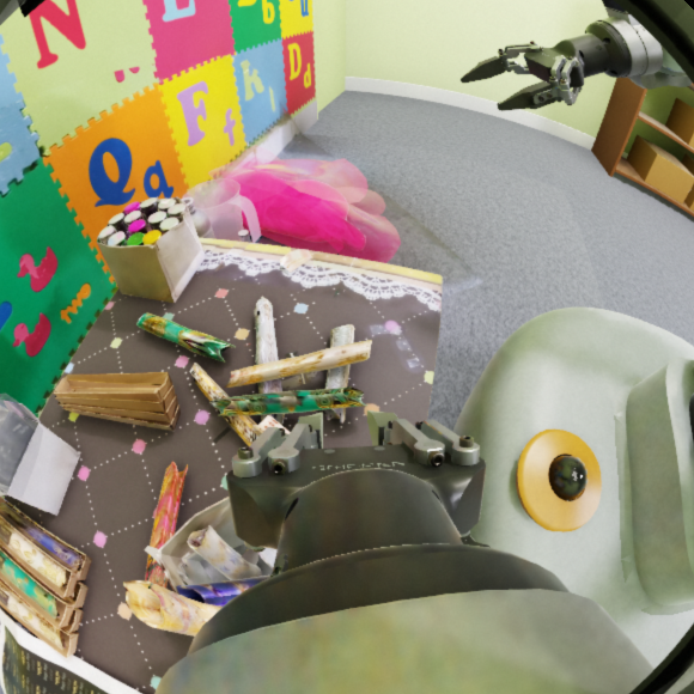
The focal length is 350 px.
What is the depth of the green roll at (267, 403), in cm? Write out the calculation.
Physical size ≈ 12.5 cm
Opposite edges: (215, 407), (361, 397)
Size in pixels = √((361 − 215)² + (407 − 397)²) = 146 px
Distance = focal length × physical size / size in pixels = 350 × 12.5 / 146 = 30.0 cm
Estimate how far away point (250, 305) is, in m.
0.38
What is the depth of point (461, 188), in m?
0.96
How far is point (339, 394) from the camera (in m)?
0.28
